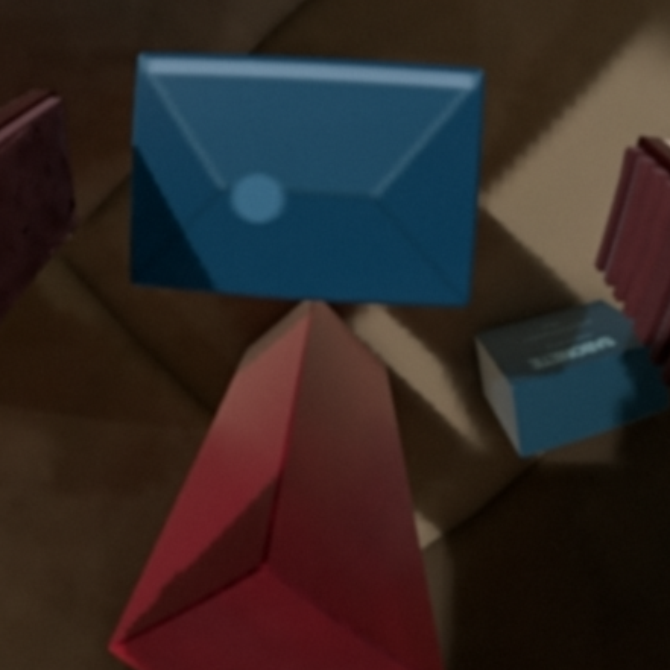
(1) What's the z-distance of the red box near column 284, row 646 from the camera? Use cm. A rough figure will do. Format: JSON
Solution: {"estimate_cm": 10}
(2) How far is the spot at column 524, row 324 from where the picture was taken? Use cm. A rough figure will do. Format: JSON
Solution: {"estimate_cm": 28}
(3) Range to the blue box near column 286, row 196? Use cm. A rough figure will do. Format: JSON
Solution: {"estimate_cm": 9}
